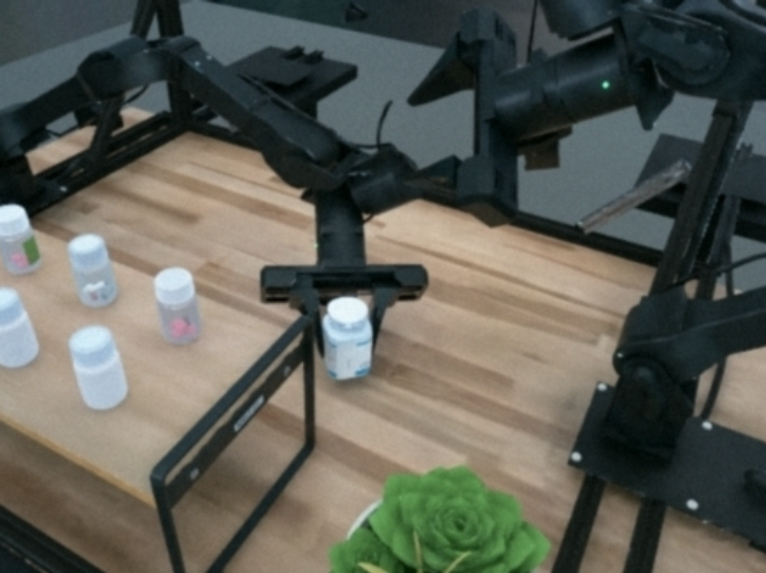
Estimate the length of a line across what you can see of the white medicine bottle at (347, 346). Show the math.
True size ≈ 4.8 cm
Endpoints: (325, 346), (370, 346)
Apparent size = 370 - 325 = 45 px
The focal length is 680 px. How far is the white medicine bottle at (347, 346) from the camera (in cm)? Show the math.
Depth = focal length · true size / apparent size = 680 · 4.8 / 45 = 72.5 cm
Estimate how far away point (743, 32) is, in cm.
43.3
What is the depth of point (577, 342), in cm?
82.8
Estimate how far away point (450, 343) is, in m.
0.82
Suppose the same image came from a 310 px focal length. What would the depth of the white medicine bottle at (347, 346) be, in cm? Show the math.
Depth = focal length · true size / apparent size = 310 · 4.8 / 45 = 33.1 cm
